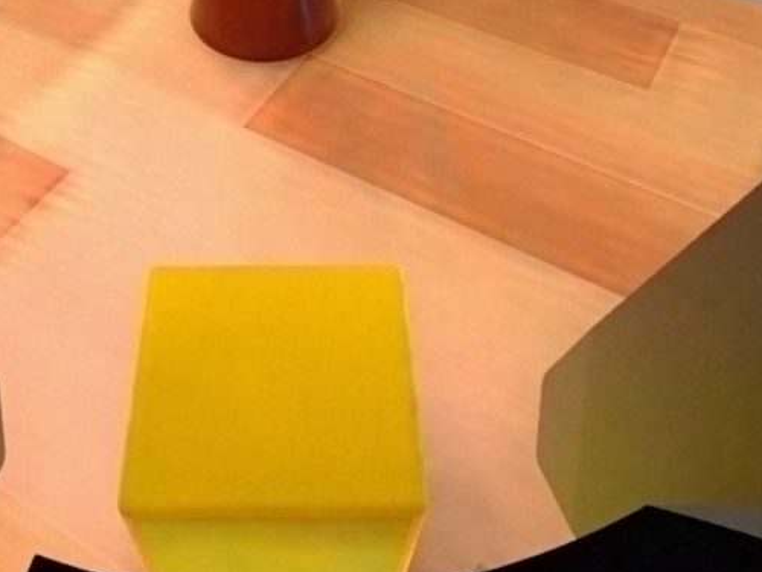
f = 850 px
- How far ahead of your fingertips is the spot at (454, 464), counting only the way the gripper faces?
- 33 millimetres
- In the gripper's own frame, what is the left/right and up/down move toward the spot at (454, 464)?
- right: 30 millimetres and down: 28 millimetres
